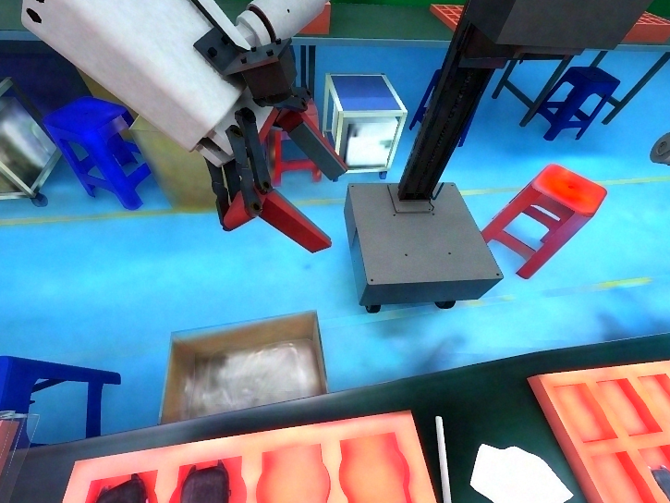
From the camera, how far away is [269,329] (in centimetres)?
77.9

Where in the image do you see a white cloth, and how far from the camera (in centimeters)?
[501,480], 42.2 centimeters

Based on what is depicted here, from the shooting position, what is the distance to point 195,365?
79.1cm

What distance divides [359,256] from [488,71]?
29.27 inches

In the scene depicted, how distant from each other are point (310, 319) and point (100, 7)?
2.408 feet

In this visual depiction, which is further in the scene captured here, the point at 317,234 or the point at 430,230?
the point at 430,230

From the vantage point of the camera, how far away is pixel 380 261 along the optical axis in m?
1.102

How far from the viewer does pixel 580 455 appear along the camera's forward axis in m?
0.425

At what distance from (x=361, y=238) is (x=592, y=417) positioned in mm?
826

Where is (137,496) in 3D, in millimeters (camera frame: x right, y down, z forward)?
(-181, 224, 249)

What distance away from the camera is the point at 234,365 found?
78.6 centimetres

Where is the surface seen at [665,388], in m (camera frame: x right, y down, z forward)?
(0.588, 0.243, 0.509)

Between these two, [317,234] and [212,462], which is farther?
[212,462]

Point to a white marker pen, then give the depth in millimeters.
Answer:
(446,497), 397 millimeters

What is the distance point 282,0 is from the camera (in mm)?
397

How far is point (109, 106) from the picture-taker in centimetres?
140.8

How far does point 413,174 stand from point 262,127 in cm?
104.0

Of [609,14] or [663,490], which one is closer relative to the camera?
[663,490]

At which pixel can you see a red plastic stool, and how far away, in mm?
[567, 194], 1324 mm

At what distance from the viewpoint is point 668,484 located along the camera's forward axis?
0.421 metres
